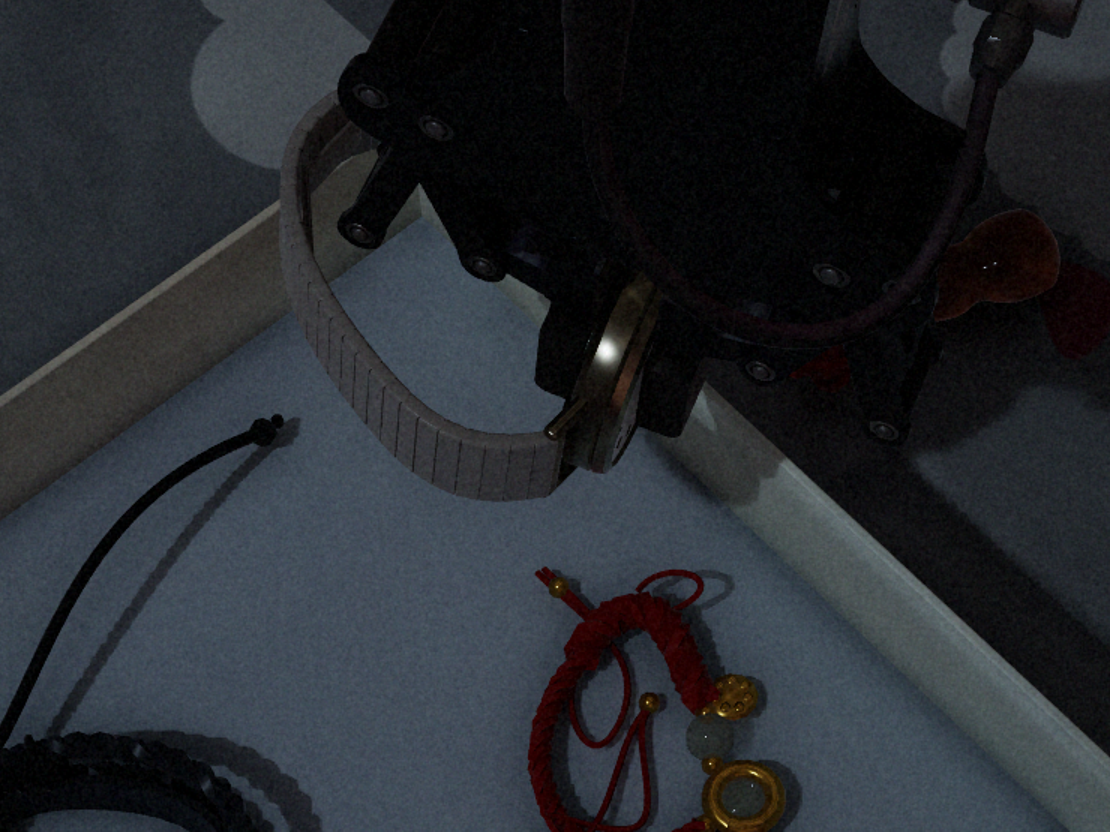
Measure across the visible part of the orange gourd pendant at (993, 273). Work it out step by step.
Physical span ≈ 1.6 cm
Edges: (981, 222), (1001, 302)
Apparent span = √((1001 − 981)² + (302 − 222)²) = 82 px
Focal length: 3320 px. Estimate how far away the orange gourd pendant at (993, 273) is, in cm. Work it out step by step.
Distance = focal length × physical span / apparent span = 3320 × 1.6 / 82 = 64.8 cm
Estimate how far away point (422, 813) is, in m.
0.57
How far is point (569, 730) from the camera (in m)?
0.58
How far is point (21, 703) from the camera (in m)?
0.57
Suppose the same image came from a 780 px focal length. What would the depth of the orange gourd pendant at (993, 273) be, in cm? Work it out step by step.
Distance = focal length × physical span / apparent span = 780 × 1.6 / 82 = 15.2 cm
